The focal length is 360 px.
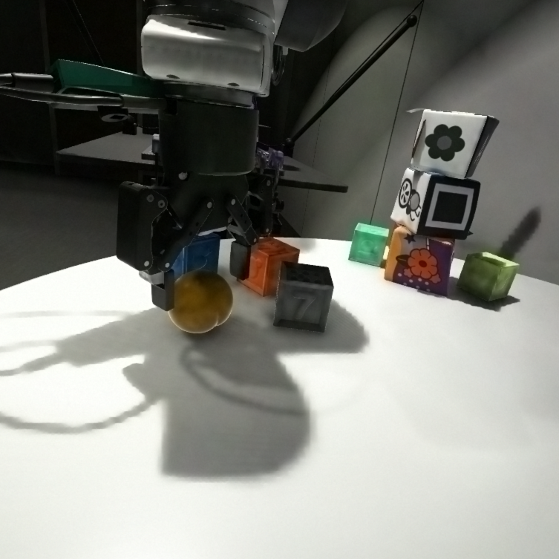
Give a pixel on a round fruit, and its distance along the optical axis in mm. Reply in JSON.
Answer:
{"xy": [203, 312], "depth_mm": 316}

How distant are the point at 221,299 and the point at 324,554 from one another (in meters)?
0.201

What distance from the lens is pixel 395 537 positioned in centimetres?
19.3

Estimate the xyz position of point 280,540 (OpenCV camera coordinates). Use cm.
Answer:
(0.1, 13.2, 18.5)

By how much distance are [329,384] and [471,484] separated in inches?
4.57

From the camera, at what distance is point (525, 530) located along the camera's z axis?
206mm

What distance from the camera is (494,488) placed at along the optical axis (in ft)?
0.752

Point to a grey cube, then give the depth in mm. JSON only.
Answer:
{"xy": [292, 303], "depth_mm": 367}

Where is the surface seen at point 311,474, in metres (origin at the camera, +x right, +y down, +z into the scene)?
(0.020, 0.119, 0.221)

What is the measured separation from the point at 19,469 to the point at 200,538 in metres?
0.108

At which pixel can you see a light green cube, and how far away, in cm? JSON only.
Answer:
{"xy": [489, 283], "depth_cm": 51.3}

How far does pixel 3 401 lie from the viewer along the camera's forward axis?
0.242 m

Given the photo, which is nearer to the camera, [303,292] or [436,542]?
[436,542]

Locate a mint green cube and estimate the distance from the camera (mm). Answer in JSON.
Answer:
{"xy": [364, 251], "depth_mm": 587}

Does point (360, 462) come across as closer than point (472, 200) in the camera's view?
Yes

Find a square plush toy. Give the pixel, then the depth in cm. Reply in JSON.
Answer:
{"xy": [436, 207], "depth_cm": 47.5}

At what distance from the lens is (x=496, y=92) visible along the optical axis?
1242 millimetres

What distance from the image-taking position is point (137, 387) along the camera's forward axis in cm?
27.0

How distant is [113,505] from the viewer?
7.48 inches

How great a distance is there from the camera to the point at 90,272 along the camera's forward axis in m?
0.430

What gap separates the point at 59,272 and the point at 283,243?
0.870 feet
